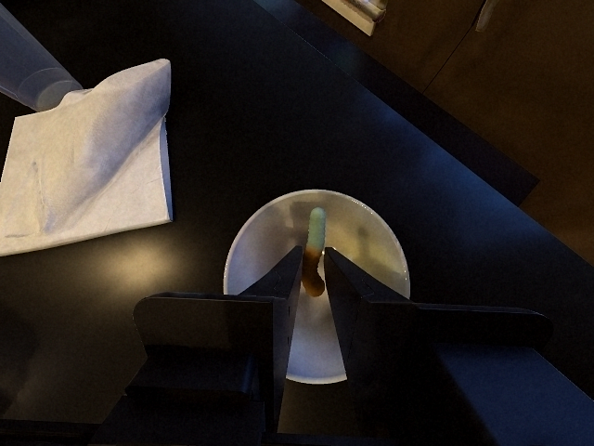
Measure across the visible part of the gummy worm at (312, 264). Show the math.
True span ≈ 5.0 cm
Endpoints: (312, 297), (314, 209)
Span in pixels = √((314 − 312)² + (297 − 209)²) = 88 px
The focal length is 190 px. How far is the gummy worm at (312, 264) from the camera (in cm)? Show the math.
Distance from the camera = focal length × true span / span in pixels = 190 × 5.0 / 88 = 10.8 cm
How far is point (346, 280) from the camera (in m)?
0.07
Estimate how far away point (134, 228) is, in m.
0.18
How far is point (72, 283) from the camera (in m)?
0.17
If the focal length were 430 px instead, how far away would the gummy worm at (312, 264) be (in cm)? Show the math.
Distance from the camera = focal length × true span / span in pixels = 430 × 5.0 / 88 = 24.4 cm
